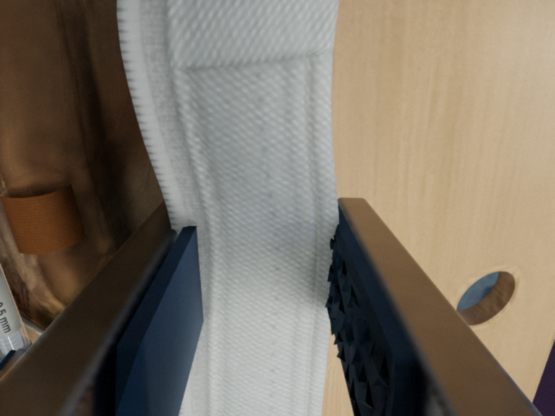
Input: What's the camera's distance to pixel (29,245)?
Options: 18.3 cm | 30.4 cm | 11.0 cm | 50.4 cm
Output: 18.3 cm
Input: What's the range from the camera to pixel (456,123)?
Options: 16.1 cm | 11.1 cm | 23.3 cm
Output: 23.3 cm
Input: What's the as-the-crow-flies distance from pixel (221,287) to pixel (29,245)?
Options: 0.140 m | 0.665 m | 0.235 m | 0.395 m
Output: 0.140 m
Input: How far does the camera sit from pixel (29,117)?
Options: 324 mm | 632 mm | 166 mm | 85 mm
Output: 166 mm
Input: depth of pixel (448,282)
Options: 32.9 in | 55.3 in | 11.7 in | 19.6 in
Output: 11.7 in
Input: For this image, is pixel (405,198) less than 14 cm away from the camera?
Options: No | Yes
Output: No
